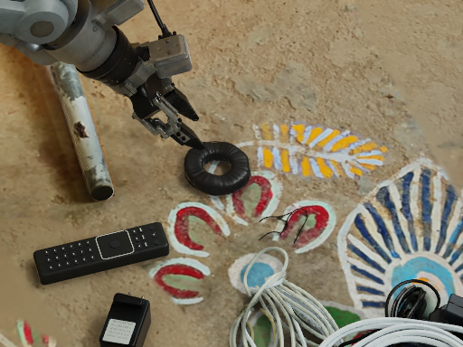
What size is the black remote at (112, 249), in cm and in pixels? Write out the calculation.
Physical size ≈ 15.8 cm
Opposite edges: (36, 268), (166, 237)
Size in the image = √((166 - 36)² + (268 - 237)²) = 134 px
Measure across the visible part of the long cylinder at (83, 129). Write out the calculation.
Physical size ≈ 3.1 cm
Opposite edges: (72, 133), (95, 126)
Size in the image = √((95 - 72)² + (133 - 126)²) = 24 px
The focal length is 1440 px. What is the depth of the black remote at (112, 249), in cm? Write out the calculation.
Depth = focal length · physical size / size in the image = 1440 · 15.8 / 134 = 169.8 cm
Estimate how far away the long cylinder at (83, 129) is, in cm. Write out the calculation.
Depth = focal length · physical size / size in the image = 1440 · 3.1 / 24 = 186.0 cm
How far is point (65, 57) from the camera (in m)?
1.631
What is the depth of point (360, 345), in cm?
154.5
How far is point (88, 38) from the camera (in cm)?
161.9
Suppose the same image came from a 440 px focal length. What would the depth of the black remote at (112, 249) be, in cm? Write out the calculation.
Depth = focal length · physical size / size in the image = 440 · 15.8 / 134 = 51.9 cm
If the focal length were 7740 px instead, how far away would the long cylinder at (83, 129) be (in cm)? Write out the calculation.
Depth = focal length · physical size / size in the image = 7740 · 3.1 / 24 = 999.8 cm
